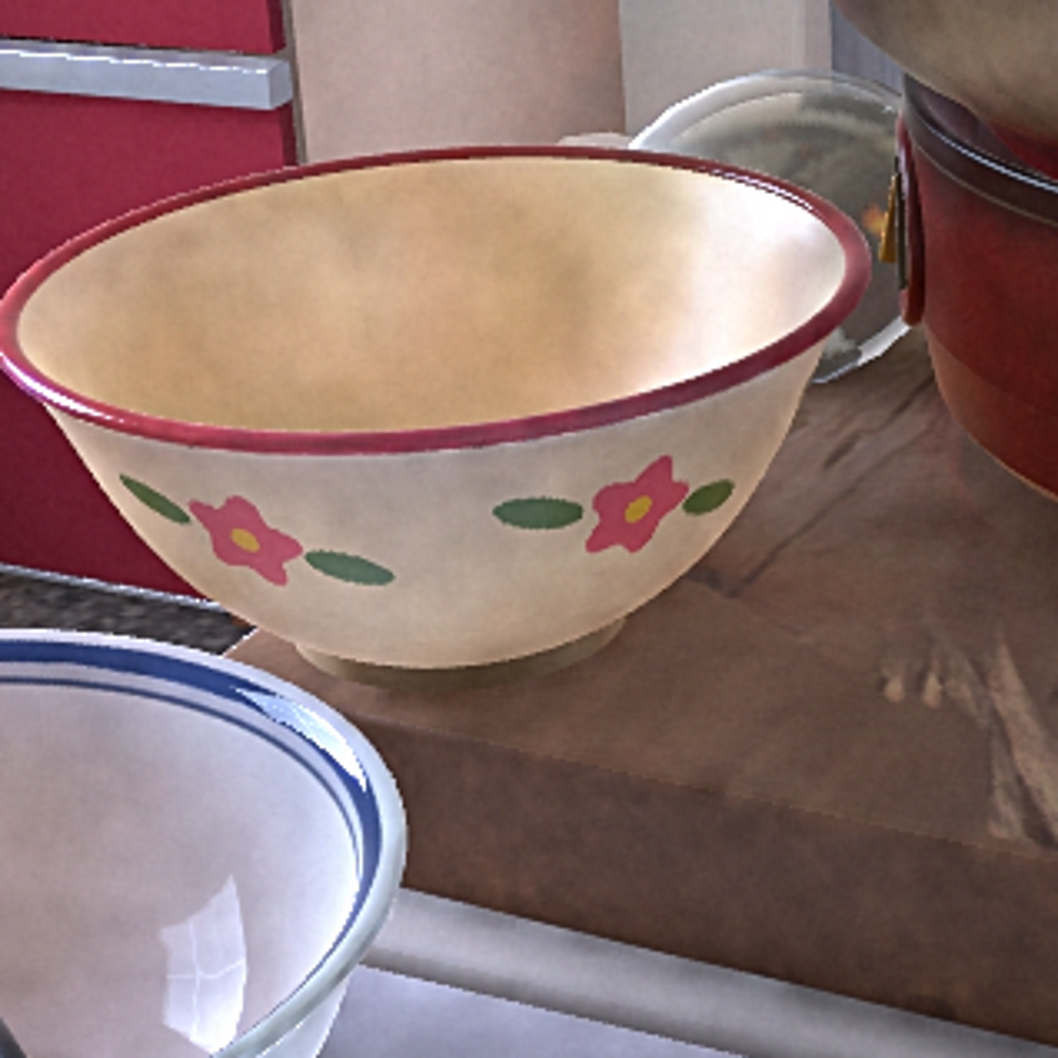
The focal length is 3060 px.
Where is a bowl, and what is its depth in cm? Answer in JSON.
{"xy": [550, 420], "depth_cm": 56.6}
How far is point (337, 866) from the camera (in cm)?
56.8
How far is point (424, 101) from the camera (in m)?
2.49
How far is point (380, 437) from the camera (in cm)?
56.5
